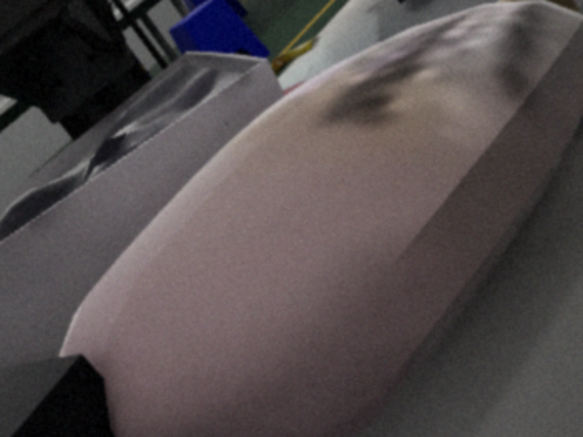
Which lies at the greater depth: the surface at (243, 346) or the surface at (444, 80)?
surface at (444, 80)
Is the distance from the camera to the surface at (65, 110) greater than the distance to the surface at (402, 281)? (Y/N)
Y
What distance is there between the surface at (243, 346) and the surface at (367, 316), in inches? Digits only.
1.0
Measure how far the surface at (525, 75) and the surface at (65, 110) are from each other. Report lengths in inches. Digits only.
37.8
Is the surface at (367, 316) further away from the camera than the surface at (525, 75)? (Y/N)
N
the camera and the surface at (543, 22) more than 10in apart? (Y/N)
N
